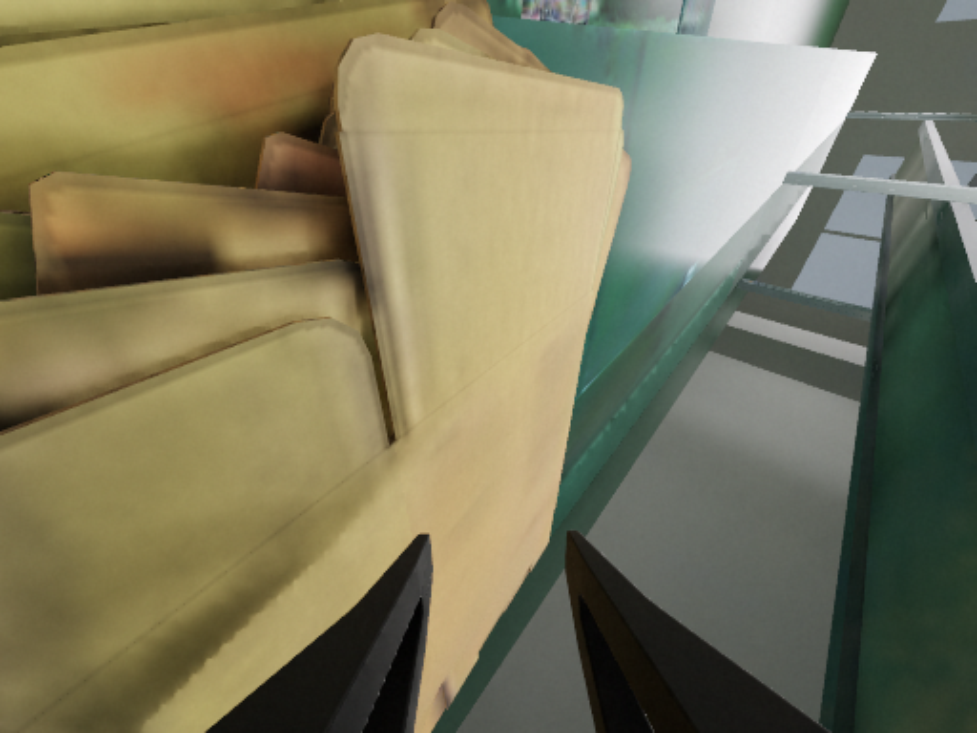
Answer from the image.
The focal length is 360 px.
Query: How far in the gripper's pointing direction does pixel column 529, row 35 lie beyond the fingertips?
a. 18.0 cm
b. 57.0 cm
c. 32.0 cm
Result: a.
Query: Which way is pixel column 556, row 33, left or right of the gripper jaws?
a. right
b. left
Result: a.
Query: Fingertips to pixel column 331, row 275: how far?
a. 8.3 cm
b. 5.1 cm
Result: a.
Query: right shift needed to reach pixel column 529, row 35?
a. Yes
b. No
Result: a.
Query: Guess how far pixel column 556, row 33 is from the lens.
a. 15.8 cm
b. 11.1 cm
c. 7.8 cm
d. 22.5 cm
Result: d.
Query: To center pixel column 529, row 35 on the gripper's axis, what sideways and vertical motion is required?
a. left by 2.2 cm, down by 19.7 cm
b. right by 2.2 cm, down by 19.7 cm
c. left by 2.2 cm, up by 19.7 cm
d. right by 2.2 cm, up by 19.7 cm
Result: d.
